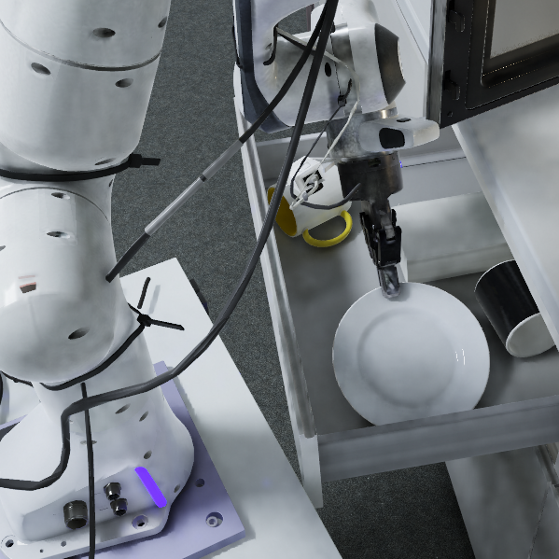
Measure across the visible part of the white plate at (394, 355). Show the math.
True size ≈ 18.8 cm
Edge pixels: (333, 363), (486, 337)
Size in the image = √((486 − 333)² + (363 − 337)²) = 155 px
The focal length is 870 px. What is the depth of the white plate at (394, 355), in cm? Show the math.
Distance from the camera = focal length × true size ÷ size in the image = 870 × 18.8 ÷ 155 = 105.5 cm
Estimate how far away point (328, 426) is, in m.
1.03
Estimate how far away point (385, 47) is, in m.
0.90
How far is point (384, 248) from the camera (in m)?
1.01
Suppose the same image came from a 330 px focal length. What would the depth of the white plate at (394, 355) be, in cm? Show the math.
Distance from the camera = focal length × true size ÷ size in the image = 330 × 18.8 ÷ 155 = 40.0 cm
